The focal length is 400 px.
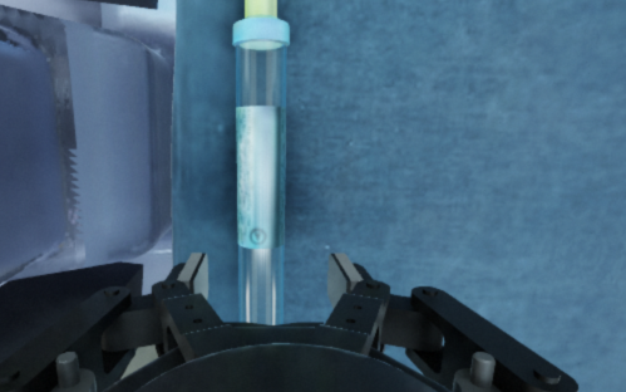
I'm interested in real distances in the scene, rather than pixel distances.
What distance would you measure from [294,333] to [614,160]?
258 millimetres

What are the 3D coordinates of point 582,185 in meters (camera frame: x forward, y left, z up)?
(0.277, -0.165, 0.005)

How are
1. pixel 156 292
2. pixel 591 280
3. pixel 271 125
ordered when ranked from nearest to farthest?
1. pixel 156 292
2. pixel 271 125
3. pixel 591 280

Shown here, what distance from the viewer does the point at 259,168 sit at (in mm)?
217

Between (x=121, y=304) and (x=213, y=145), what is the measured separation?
0.137m

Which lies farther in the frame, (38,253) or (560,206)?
(38,253)

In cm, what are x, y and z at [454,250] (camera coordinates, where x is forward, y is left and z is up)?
(27.4, -9.0, -3.7)

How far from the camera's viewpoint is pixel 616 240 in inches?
11.30

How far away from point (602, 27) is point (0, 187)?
0.406 metres

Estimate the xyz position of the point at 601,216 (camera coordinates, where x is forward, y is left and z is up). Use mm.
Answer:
(283, -180, -15)

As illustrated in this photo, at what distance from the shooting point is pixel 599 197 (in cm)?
28.0

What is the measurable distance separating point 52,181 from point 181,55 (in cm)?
21.3

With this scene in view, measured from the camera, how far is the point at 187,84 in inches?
9.17

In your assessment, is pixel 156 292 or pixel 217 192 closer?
pixel 156 292

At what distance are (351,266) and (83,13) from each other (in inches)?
22.38

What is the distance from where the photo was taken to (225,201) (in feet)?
0.812

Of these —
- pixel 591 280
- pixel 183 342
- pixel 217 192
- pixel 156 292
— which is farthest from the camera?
pixel 591 280

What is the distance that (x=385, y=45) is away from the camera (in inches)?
9.66

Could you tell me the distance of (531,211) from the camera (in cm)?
27.6

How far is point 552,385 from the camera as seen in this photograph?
9.5 cm

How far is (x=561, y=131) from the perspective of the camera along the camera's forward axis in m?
0.269

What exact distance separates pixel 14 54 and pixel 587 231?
43.1 centimetres
